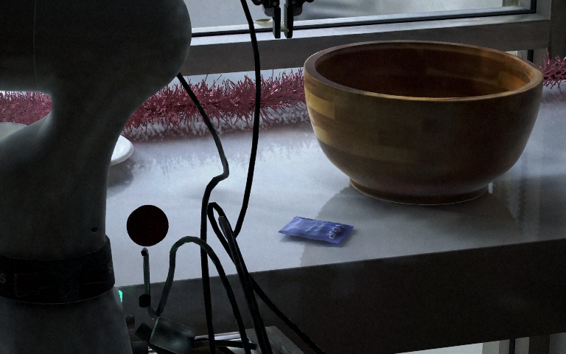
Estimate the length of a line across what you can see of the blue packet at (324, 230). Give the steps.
True size: about 7.2 cm
Opposite edges: (286, 224), (346, 234)
Apparent size = sqrt((346 - 286)^2 + (234 - 224)^2) = 61 px
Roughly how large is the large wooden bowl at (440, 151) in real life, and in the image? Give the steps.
True size: about 27.0 cm
Opposite edges: (310, 118), (533, 127)
Apparent size = sqrt((533 - 310)^2 + (127 - 118)^2) = 223 px
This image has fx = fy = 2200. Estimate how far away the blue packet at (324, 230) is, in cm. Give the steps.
Distance from the camera = focal length * true size / apparent size = 2200 * 7.2 / 61 = 259.7 cm
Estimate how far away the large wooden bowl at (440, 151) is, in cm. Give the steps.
Distance from the camera = focal length * true size / apparent size = 2200 * 27.0 / 223 = 266.4 cm
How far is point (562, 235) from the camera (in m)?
2.577
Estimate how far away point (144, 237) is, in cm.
194.2
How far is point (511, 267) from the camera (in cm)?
255.3
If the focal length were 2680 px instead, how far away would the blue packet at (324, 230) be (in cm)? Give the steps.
Distance from the camera = focal length * true size / apparent size = 2680 * 7.2 / 61 = 316.3 cm
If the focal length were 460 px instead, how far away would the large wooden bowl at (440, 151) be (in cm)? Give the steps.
Distance from the camera = focal length * true size / apparent size = 460 * 27.0 / 223 = 55.7 cm
